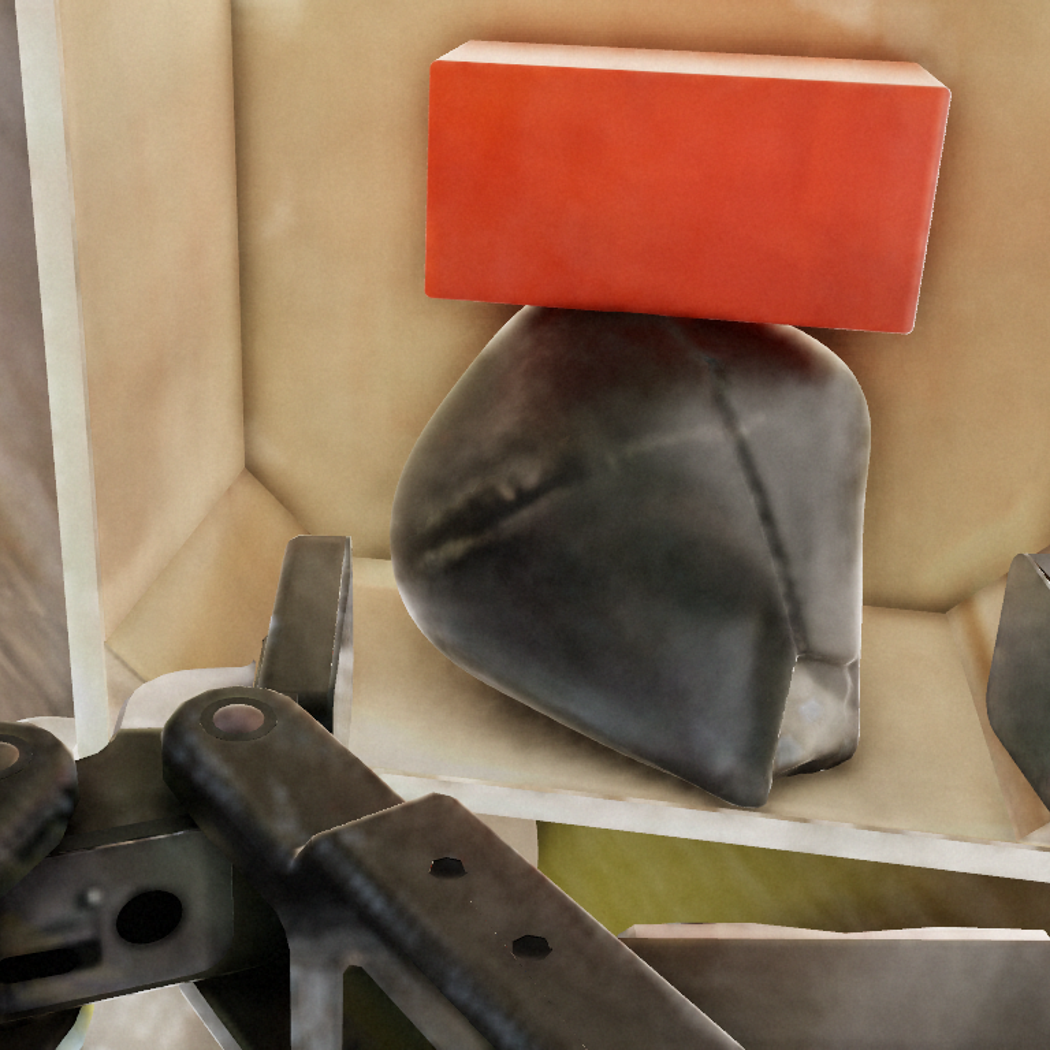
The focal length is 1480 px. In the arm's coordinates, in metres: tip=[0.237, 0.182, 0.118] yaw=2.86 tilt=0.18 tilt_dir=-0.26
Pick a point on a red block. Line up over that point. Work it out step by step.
Red block: at (770, 152)
Going straight down, the gripper lands at: (674, 440)
Gap right in the image ≈ 0.007 m
Gap up in the image ≈ 0.047 m
Image right, in the arm's axes = (cos(yaw), sin(yaw)) = (cos(2.86), sin(2.86)) = (-0.961, 0.278)
Image up, in the arm's axes = (-sin(yaw), cos(yaw)) = (-0.278, -0.961)
Move = gap right × image right + gap up × image up = 0.007 × (-0.961, 0.278) + 0.047 × (-0.278, -0.961) = (-0.020, -0.043) m
Goal = tip + move = (0.237, 0.182) + (-0.020, -0.043) = (0.217, 0.139) m
Distance to move = √((-0.020)² + (-0.043)²) = 0.047 m
Lined up to begin with (within 0.02 m)? 0.047 ≥ 0.02, so no
